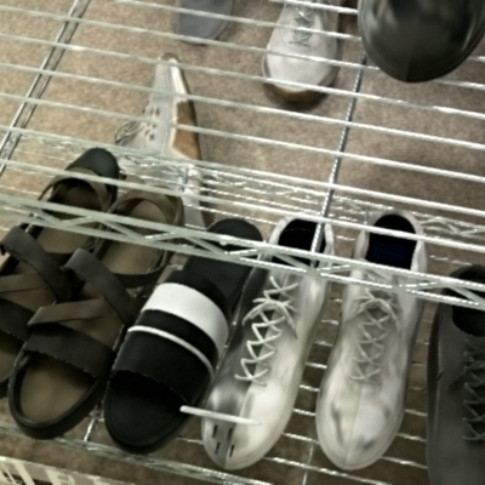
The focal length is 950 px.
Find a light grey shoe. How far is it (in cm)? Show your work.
Pixel: (359, 397)
Edges: (324, 372), (408, 388)
Size in pixels = √((408 - 324)² + (388 - 372)²) = 86 px
True size ≈ 9.4 cm
Depth = focal length · true size / size in pixels = 950 · 9.4 / 86 = 103.8 cm
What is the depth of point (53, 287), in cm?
105.4
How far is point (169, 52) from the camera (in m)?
1.410
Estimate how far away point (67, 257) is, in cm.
107.9
